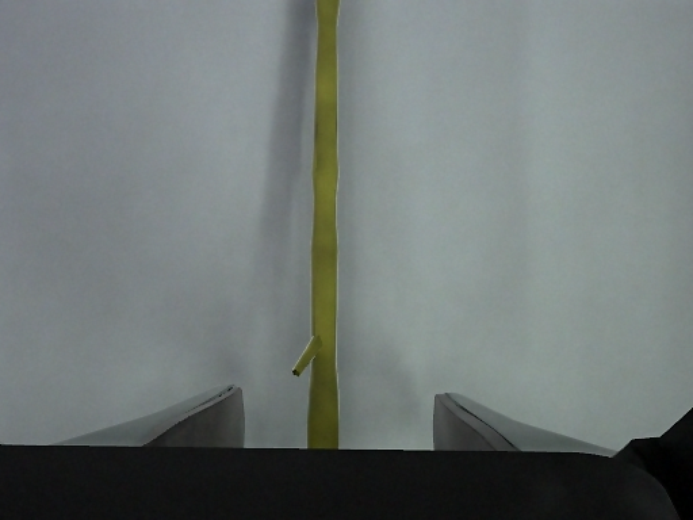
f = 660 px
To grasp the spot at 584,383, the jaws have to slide right.
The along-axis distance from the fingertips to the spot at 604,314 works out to 2.3 centimetres.
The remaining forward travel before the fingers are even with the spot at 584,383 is 1.2 centimetres.
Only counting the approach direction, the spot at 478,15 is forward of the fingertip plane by 7.1 centimetres.
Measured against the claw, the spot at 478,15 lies right.
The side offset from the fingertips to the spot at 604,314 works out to 6.3 centimetres right.
